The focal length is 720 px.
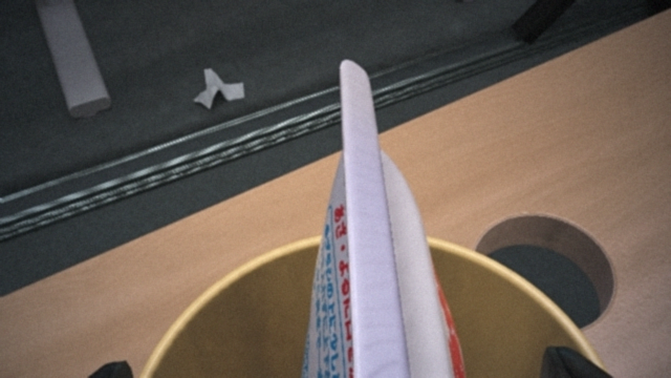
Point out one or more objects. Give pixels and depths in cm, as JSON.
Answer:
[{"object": "white toothpaste tube", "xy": [369, 237], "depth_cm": 7.6}]

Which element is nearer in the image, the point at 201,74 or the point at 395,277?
the point at 395,277

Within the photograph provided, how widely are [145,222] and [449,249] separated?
0.976 meters

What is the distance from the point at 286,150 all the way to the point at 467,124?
868 millimetres

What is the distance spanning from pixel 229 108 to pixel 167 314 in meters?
0.998

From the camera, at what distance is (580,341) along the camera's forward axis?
13.1cm

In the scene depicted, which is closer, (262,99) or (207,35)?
(262,99)

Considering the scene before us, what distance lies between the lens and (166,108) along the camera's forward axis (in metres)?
1.226

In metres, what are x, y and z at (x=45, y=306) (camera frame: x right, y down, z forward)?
(-0.103, 0.042, 0.256)

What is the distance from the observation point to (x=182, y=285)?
0.850ft

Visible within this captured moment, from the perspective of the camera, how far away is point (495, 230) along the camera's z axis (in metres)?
0.275

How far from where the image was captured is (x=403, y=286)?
3.33 inches

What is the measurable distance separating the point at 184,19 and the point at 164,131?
0.302 metres

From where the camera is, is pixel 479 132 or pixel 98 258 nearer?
pixel 98 258

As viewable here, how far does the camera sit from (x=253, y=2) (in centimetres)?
141.8

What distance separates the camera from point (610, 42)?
33.4cm

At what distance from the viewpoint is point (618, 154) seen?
291 mm

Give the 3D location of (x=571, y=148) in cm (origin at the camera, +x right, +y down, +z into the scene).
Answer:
(9.7, -1.7, 29.4)
